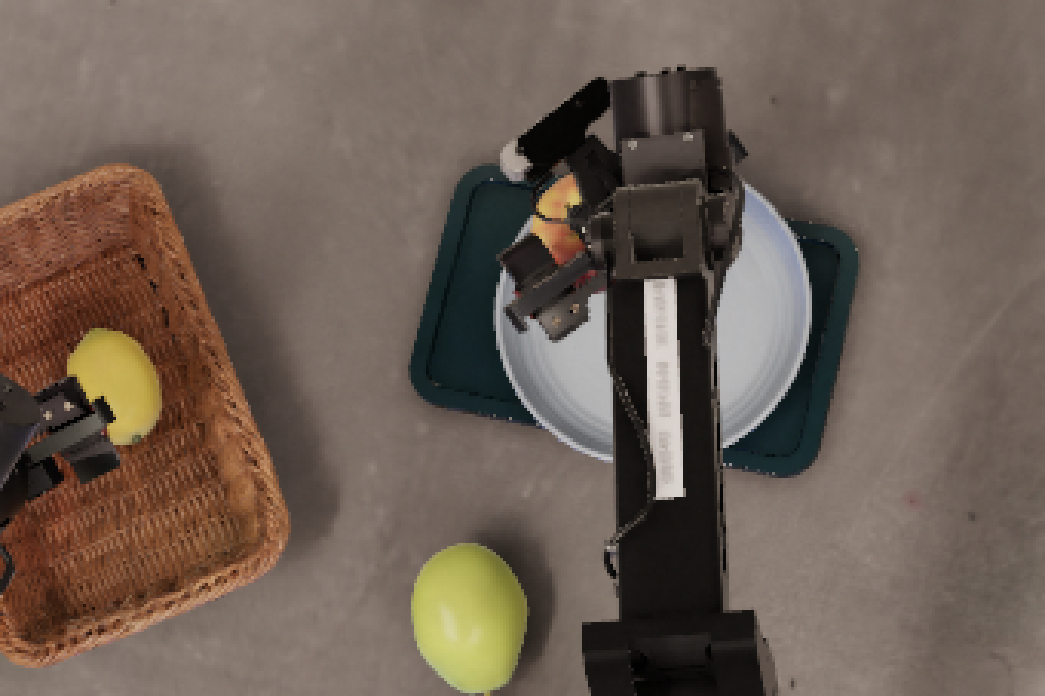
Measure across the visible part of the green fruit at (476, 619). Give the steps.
True span ~ 6.9 cm
Opposite edges: (413, 619), (527, 619)
Apparent span = 527 - 413 = 114 px
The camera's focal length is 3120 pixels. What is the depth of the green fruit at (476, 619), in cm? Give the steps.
Distance = focal length * true span / apparent span = 3120 * 6.9 / 114 = 188.8 cm
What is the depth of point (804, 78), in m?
2.010
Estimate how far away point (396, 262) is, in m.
2.024
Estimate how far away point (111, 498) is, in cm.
199.3
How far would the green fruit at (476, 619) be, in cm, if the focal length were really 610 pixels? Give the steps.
Distance = focal length * true span / apparent span = 610 * 6.9 / 114 = 36.9 cm
